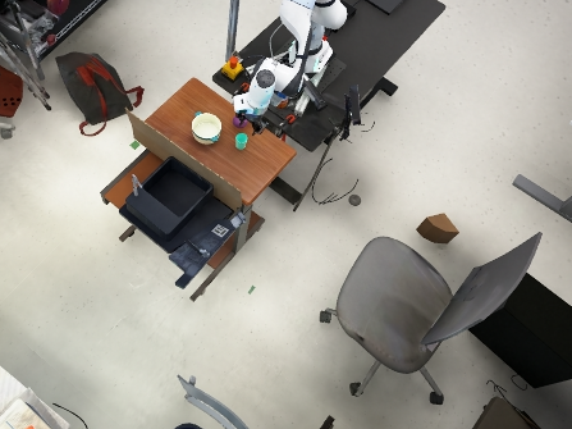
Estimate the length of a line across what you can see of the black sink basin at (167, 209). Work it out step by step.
Physical size ≈ 46.7 cm
Edges: (132, 175), (214, 254)
Size in the image = sqrt((214 - 132)^2 + (254 - 175)^2) = 114 px
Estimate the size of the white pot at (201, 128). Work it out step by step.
Physical size ≈ 12.4 cm
Edges: (192, 125), (219, 131)
Size in the image = sqrt((219 - 192)^2 + (131 - 125)^2) = 28 px
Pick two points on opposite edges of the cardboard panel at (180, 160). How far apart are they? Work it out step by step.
Physical size ≈ 60.3 cm
Edges: (130, 124), (241, 204)
Size in the image = sqrt((241 - 130)^2 + (204 - 124)^2) = 137 px
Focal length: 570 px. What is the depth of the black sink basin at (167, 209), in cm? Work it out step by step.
Distance from the camera = focal length * physical size / size in the image = 570 * 46.7 / 114 = 233.5 cm
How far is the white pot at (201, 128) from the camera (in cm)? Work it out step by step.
Distance from the camera = focal length * physical size / size in the image = 570 * 12.4 / 28 = 252.4 cm
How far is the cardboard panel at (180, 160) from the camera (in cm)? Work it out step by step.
Distance from the camera = focal length * physical size / size in the image = 570 * 60.3 / 137 = 250.9 cm
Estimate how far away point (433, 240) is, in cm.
319.2
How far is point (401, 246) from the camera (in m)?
2.638
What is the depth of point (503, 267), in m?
2.275
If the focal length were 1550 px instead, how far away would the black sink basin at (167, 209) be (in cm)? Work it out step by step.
Distance from the camera = focal length * physical size / size in the image = 1550 * 46.7 / 114 = 635.0 cm
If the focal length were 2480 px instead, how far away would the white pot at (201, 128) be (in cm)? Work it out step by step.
Distance from the camera = focal length * physical size / size in the image = 2480 * 12.4 / 28 = 1098.3 cm
